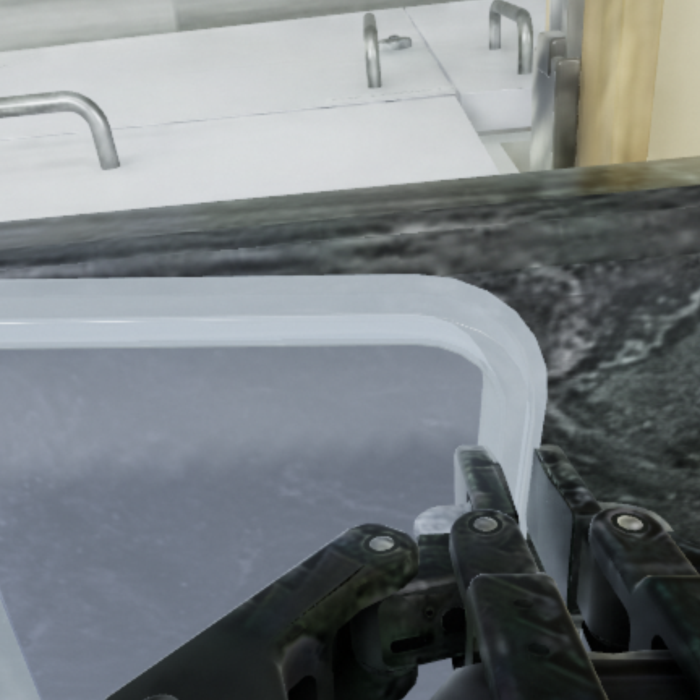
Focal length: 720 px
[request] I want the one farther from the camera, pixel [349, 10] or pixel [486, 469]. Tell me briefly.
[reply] Farther: pixel [349, 10]
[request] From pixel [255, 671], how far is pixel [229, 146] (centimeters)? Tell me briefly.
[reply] 25.2 cm or so.
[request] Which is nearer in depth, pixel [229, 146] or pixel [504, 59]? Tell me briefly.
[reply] Pixel [229, 146].
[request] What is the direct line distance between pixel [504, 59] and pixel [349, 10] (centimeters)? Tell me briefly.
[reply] Close to 57.6 cm.
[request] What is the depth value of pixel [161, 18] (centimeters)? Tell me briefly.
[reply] Maybe 94.4 cm.
